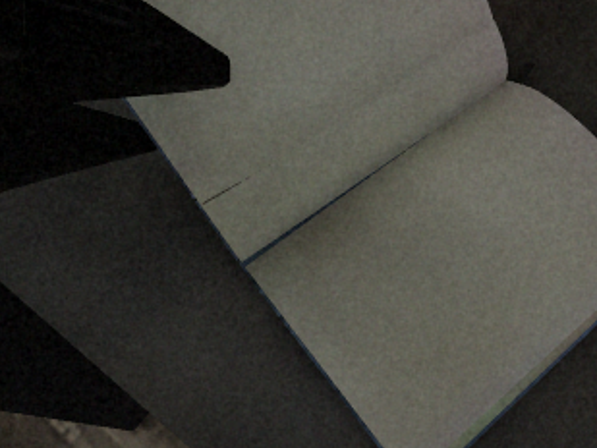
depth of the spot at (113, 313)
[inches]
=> approx. 11.7 inches
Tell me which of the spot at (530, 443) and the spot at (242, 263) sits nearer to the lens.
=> the spot at (530, 443)
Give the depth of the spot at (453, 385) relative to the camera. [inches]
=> approx. 9.4 inches
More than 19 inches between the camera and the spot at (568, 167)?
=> no
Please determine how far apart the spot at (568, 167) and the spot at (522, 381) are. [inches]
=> approx. 5.1 inches
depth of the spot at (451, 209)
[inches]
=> approx. 10.7 inches
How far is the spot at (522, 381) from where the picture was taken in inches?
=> approx. 9.4 inches
